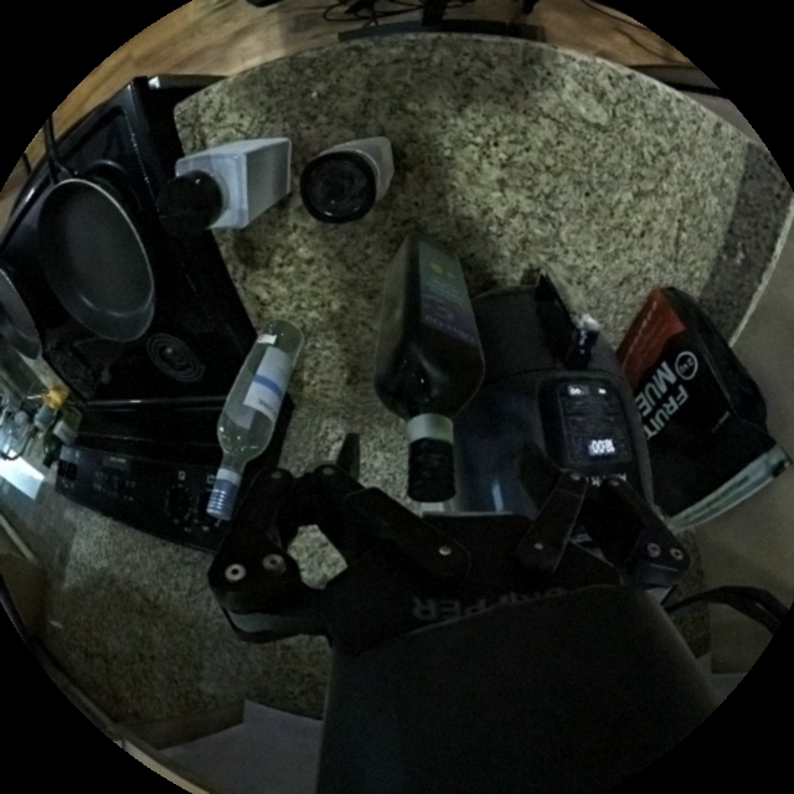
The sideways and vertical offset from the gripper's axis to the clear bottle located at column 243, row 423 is 20.6 centimeters to the left and 5.4 centimeters down.
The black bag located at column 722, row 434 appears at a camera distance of 23.4 centimeters.
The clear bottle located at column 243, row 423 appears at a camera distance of 33.1 centimeters.
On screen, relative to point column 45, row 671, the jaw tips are higher.
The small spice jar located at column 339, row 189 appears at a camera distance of 16.4 centimeters.
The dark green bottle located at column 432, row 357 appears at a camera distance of 21.0 centimeters.
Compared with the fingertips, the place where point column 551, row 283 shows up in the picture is higher.
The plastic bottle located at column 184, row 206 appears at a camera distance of 16.4 centimeters.
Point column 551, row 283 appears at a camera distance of 29.1 centimeters.
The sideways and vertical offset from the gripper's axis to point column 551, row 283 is 14.3 centimeters to the right and 10.6 centimeters up.
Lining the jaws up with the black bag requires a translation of 39.5 centimeters to the right and 4.2 centimeters down.
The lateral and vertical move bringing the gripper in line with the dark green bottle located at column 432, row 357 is 0.0 centimeters to the left and 3.7 centimeters up.
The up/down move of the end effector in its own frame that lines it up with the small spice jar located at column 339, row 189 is 15.3 centimeters up.
